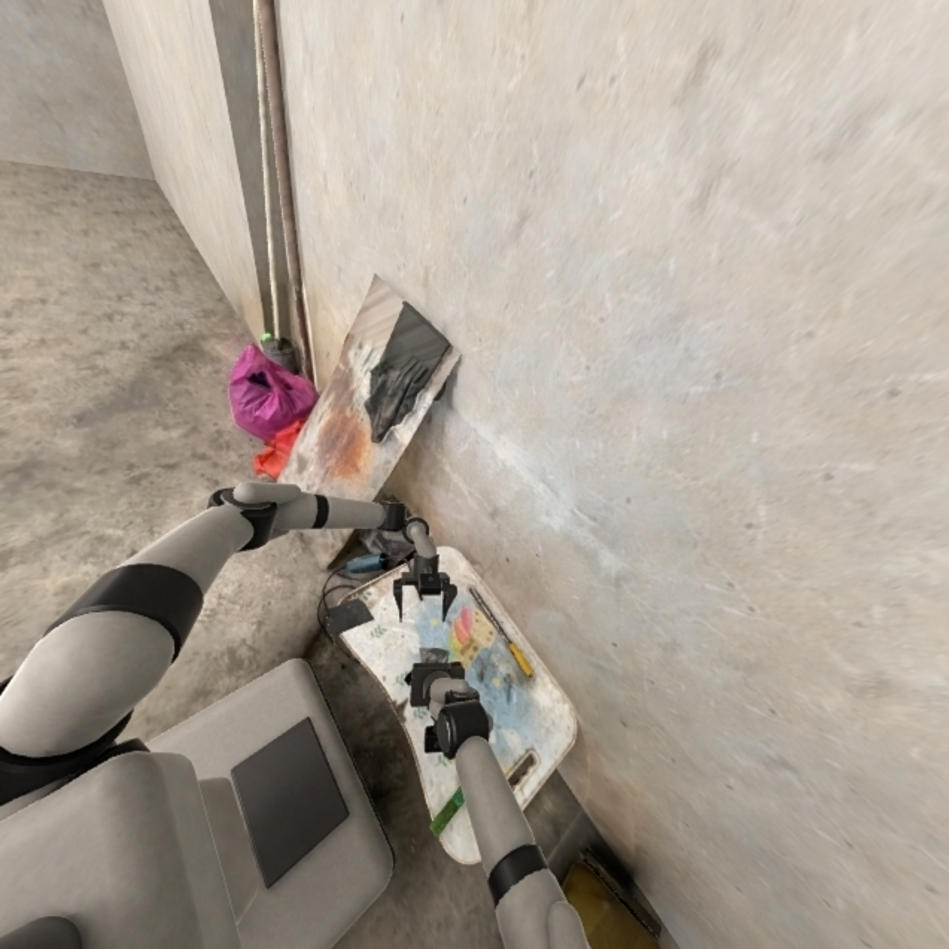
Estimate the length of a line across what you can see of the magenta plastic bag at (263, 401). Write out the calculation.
Physical span ≈ 28.9 cm
Edge pixels: (244, 430), (285, 369)
Span in the image = √((285 − 244)² + (430 − 369)²) = 73 px
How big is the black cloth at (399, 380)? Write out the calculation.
Physical span ≈ 33.9 cm
Edge pixels: (371, 442), (427, 321)
Span in the image = √((427 − 371)² + (442 − 321)²) = 133 px
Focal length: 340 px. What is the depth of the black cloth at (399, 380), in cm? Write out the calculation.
Distance = focal length × physical span / span in the image = 340 × 33.9 / 133 = 86.7 cm
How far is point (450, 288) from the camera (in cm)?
70.4
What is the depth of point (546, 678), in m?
0.879
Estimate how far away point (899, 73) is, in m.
0.257
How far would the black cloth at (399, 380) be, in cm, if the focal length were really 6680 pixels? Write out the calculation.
Distance = focal length × physical span / span in the image = 6680 × 33.9 / 133 = 1702.6 cm
